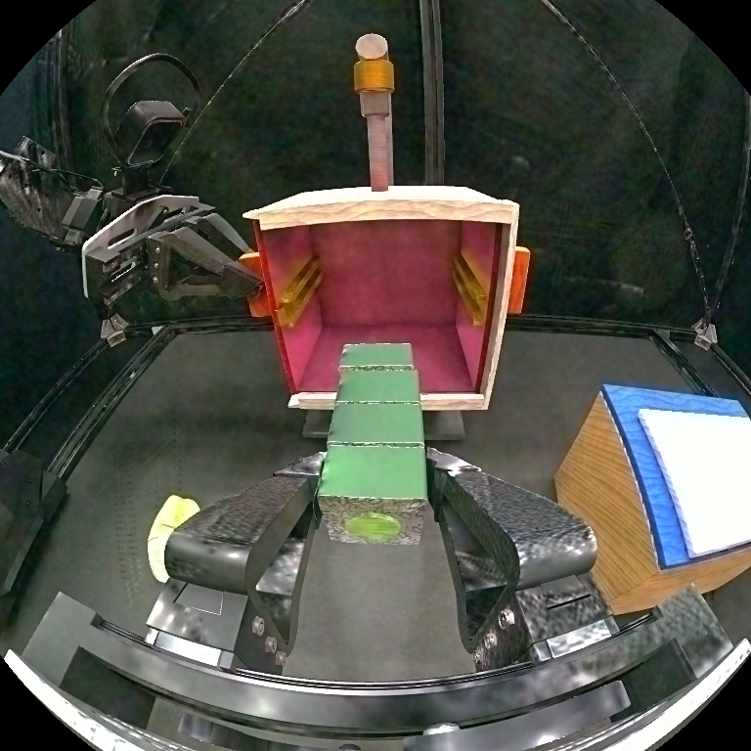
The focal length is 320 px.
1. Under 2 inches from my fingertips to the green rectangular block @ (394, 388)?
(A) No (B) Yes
B
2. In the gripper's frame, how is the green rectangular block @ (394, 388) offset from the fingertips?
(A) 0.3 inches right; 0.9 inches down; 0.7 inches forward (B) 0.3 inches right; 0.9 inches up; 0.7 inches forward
B
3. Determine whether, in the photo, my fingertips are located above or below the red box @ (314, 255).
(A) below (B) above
A
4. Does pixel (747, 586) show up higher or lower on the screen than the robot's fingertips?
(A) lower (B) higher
A
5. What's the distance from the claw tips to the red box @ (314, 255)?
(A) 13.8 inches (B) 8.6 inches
B
